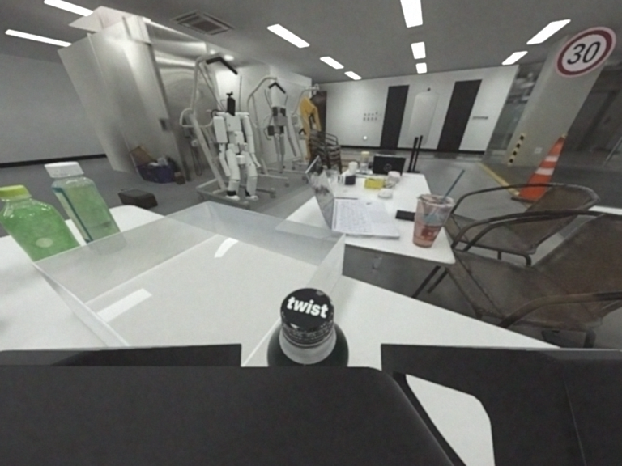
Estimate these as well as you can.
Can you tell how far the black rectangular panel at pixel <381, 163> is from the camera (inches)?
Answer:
59.1 inches.
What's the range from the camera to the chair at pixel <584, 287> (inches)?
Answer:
30.7 inches.
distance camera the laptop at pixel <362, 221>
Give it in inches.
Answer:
30.5 inches.
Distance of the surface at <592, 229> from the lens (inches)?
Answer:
32.0 inches.
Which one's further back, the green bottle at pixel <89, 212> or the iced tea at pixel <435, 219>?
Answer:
The iced tea.
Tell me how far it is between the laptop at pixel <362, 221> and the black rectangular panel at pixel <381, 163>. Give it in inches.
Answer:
36.8 inches.
